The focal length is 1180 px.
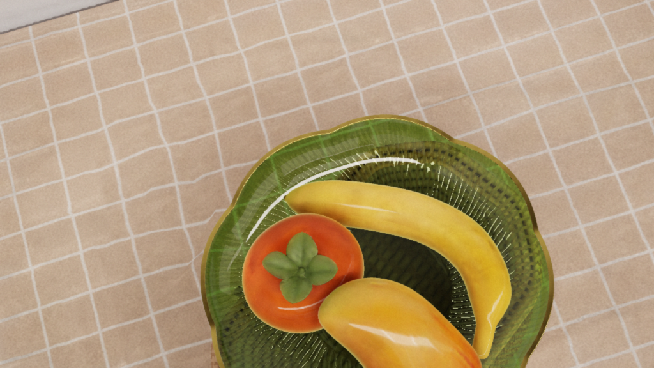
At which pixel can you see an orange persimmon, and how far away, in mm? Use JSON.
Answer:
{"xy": [296, 282], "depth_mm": 817}

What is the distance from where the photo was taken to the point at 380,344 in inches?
30.52

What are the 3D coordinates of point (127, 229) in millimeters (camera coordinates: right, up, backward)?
(-180, -41, -1070)

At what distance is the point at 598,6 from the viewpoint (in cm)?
112.4

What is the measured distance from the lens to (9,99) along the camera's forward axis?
44.54 inches

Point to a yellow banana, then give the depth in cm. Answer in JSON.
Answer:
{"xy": [343, 200], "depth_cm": 85.7}

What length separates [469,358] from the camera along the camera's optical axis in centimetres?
79.3

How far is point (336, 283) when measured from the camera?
812mm

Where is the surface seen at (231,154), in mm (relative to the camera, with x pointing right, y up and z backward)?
(-88, 27, -1091)

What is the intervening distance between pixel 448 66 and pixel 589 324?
27.5cm

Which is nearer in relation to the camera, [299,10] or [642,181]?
[642,181]

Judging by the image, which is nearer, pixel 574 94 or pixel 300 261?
pixel 300 261

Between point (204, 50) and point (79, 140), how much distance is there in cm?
14.6

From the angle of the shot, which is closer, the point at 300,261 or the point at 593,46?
the point at 300,261

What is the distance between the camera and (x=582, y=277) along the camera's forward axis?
1.02 metres

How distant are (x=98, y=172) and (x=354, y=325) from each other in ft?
1.33

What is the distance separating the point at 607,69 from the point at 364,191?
354 mm

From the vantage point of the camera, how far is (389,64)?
111.6 centimetres

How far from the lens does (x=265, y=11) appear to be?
1148 mm
